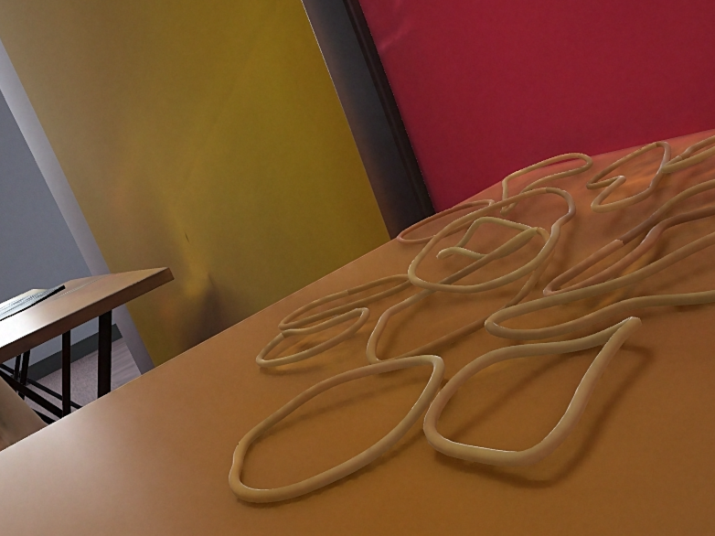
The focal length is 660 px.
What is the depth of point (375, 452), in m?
0.093
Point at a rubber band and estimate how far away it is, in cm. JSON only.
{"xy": [325, 479], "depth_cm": 9.3}
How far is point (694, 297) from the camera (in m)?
0.098
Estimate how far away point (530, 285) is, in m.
0.135
